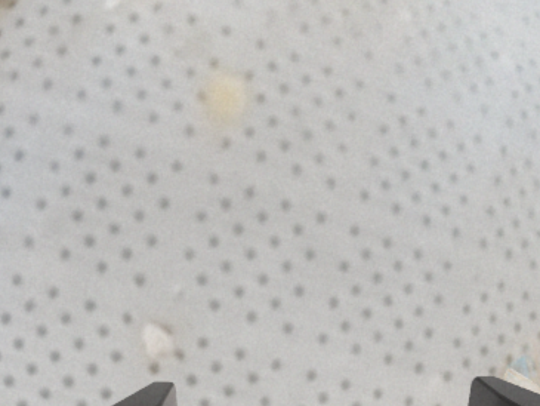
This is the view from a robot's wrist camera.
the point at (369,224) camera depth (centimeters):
20.4
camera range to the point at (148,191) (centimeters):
18.9
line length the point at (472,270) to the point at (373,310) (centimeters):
4.5
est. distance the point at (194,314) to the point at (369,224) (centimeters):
7.1
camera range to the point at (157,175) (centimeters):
19.1
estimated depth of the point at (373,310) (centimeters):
20.0
